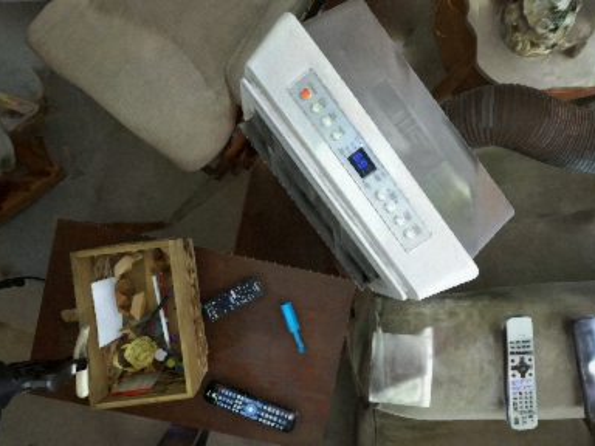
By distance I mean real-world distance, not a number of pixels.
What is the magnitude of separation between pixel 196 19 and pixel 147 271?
620mm

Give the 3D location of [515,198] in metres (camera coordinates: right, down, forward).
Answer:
(0.807, -0.089, 1.367)

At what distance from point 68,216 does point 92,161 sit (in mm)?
216

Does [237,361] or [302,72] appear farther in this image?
[237,361]

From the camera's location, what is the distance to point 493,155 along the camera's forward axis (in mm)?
1368

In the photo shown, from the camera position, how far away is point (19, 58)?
1.44 metres

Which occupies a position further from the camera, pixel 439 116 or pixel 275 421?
pixel 275 421

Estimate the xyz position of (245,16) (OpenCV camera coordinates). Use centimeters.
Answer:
(-12.7, -51.3, 95.3)

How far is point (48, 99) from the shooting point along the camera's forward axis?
1437 mm

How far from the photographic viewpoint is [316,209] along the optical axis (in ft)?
2.15

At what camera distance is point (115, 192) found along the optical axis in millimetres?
1432

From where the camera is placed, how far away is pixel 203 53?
37.47 inches

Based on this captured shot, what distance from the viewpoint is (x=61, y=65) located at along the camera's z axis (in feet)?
3.07

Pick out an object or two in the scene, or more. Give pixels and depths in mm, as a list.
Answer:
- wooden box [98, 267]: 789 mm
- yellow tape measure [138, 349]: 799 mm
- black tv remote [270, 414]: 812 mm
- white air cooler [347, 72]: 577 mm

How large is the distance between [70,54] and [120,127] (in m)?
0.51

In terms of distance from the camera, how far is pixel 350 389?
140.6cm

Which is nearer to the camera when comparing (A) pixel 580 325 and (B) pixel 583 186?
(A) pixel 580 325

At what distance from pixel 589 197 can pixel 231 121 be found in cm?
131.7
